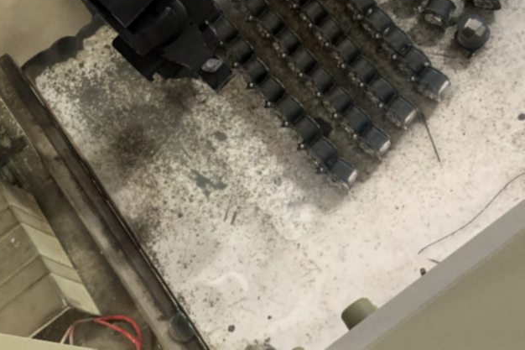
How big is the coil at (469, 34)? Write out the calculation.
Physical size ≈ 3.7 cm
Edges: (460, 46), (483, 19)
Apparent size = √((483 − 460)² + (46 − 19)²) = 35 px
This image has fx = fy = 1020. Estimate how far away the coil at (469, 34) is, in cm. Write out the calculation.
Distance from the camera = focal length × physical size ÷ apparent size = 1020 × 3.7 ÷ 35 = 107.8 cm
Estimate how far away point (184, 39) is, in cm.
100.7
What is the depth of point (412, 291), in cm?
62.6
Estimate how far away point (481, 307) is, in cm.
61.2
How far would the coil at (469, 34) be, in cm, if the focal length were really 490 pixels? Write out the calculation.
Distance from the camera = focal length × physical size ÷ apparent size = 490 × 3.7 ÷ 35 = 51.8 cm
